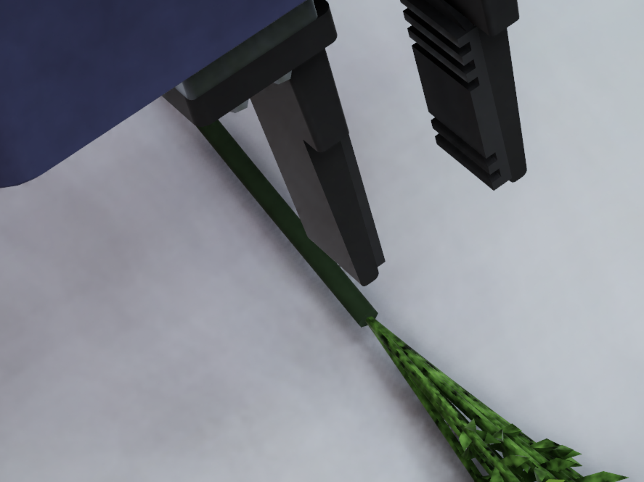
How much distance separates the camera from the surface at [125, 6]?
around 38.2 centimeters
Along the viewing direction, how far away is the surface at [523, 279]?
around 55.3 centimeters
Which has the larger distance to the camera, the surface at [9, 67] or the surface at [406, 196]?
the surface at [406, 196]
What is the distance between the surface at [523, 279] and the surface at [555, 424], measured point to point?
around 3.2 centimeters
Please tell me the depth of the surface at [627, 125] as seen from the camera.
around 57.4 centimeters
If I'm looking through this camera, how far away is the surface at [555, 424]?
around 53.7 centimeters
